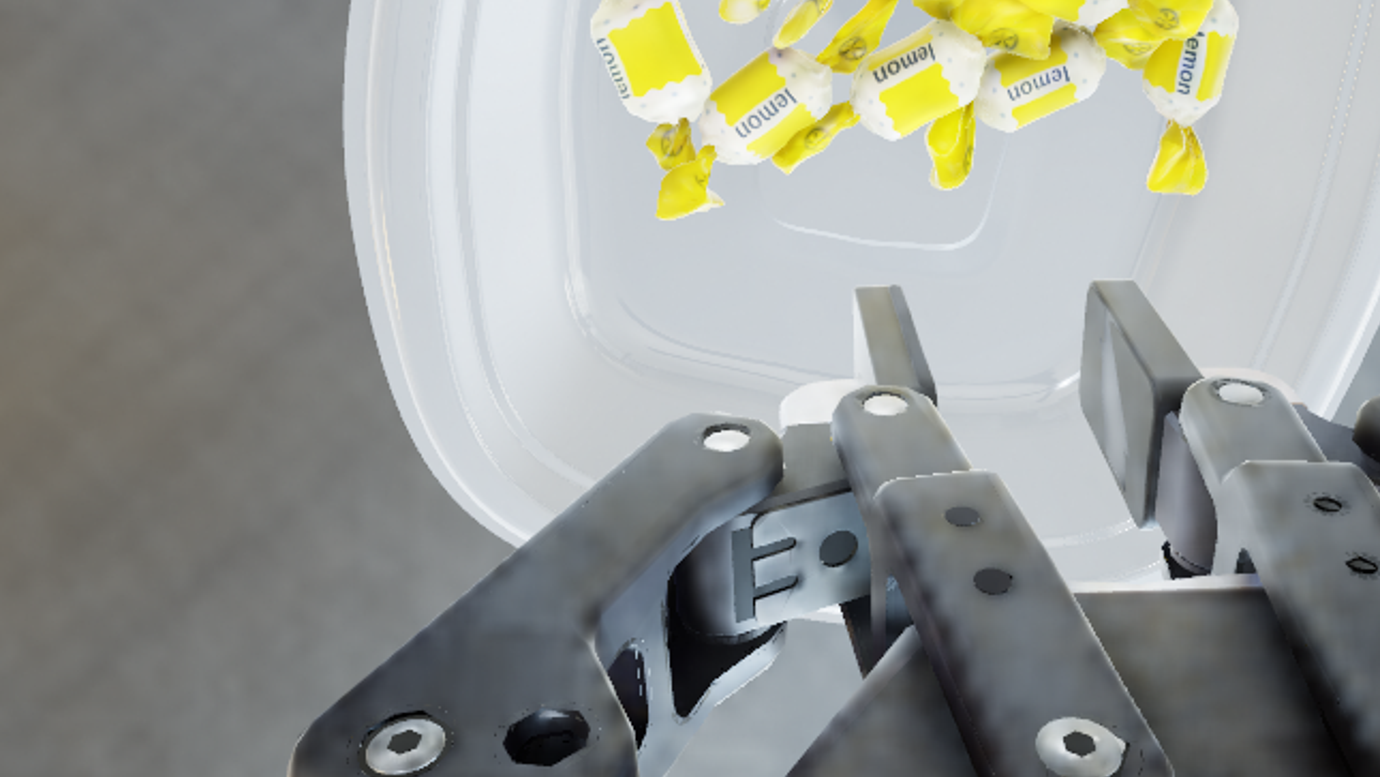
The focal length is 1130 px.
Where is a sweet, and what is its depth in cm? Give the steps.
Position in the image: (1017, 101)
Endpoints: (927, 149), (1135, 17)
Size in pixels = sqrt((1135 - 927)^2 + (149 - 17)^2) = 246 px
Real size: about 4.6 cm
Depth = focal length * real size / size in pixels = 1130 * 4.6 / 246 = 21.1 cm
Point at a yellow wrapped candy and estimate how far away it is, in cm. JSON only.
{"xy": [1190, 73], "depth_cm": 21.8}
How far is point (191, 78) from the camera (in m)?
0.22
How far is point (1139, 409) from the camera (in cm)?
14.4
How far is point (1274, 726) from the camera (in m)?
0.08
